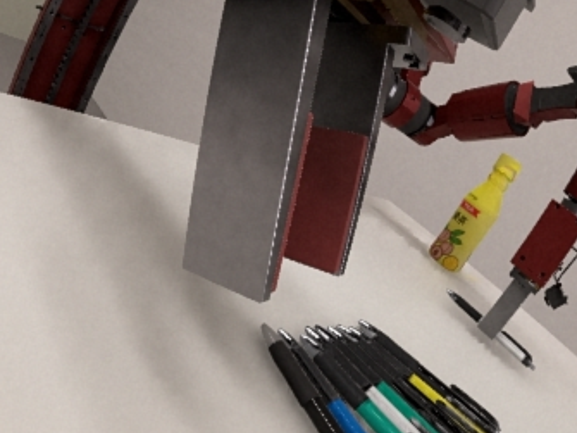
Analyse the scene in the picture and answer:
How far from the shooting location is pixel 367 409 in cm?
20.7

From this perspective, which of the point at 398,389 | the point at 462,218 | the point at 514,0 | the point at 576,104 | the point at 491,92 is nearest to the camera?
the point at 514,0

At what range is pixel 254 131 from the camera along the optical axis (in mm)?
89

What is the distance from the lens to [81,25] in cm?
57.6

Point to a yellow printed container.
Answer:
(469, 216)

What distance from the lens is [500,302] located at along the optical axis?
430mm

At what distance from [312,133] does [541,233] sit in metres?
0.326

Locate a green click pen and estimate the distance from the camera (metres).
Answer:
(378, 421), 0.202 metres

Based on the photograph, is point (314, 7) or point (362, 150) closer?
point (314, 7)

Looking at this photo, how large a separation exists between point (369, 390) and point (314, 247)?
0.440ft

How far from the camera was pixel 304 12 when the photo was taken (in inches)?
3.17

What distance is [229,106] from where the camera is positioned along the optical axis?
0.092 meters

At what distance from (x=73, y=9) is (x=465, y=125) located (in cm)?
62.3

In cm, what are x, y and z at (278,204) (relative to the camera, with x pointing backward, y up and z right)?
(-8.7, 0.2, -0.2)

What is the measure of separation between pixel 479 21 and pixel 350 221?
0.067 m

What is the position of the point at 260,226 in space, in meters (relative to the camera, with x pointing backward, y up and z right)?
(-0.090, -0.002, -0.006)

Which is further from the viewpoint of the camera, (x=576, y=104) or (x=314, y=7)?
(x=576, y=104)

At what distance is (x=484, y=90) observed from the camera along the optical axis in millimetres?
481

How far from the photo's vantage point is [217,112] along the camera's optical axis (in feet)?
0.307
